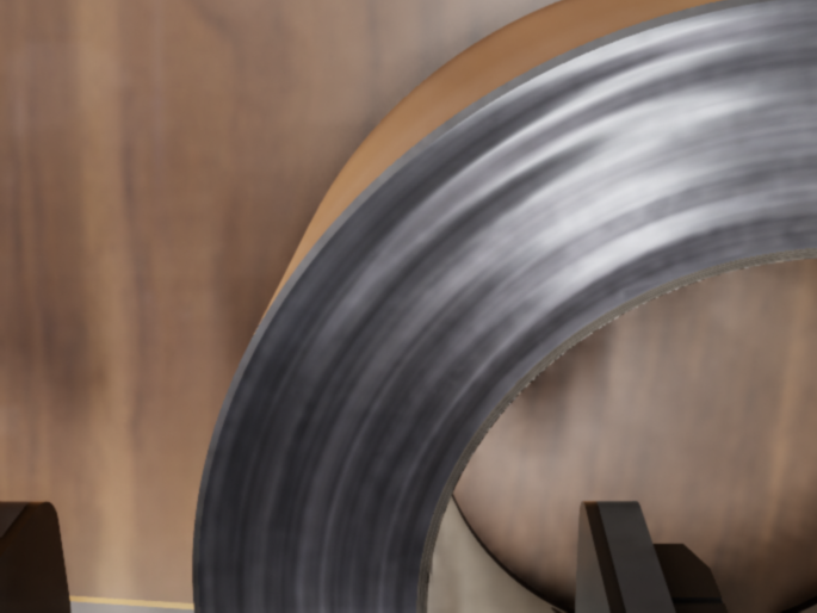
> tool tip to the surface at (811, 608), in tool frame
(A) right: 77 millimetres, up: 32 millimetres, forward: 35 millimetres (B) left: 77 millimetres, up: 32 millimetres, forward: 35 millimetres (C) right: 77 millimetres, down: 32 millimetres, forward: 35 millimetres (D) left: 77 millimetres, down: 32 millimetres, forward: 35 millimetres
(C) right: 77 millimetres, down: 32 millimetres, forward: 35 millimetres
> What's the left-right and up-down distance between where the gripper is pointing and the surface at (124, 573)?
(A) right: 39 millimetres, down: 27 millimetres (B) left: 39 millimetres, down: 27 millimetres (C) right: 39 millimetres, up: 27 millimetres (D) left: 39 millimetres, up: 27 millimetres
(B) left: 39 millimetres, down: 27 millimetres
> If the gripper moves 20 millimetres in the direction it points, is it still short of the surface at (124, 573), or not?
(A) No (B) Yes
(B) Yes
